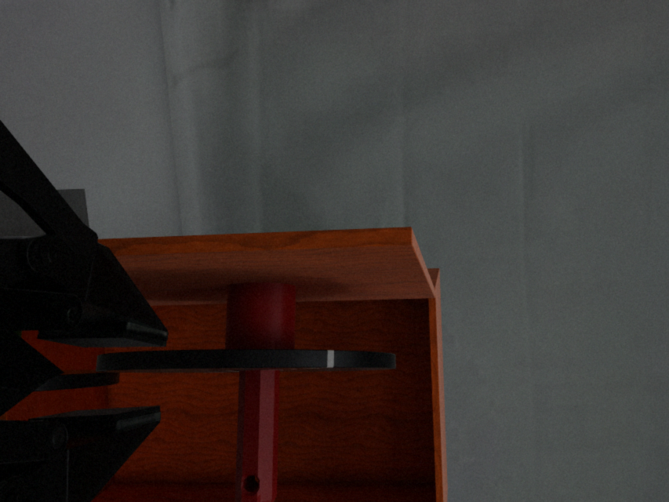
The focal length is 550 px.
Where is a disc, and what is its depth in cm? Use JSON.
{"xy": [210, 363], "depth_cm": 20.8}
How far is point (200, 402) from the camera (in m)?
0.515
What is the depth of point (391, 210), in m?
1.086
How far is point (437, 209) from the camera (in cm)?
107.8
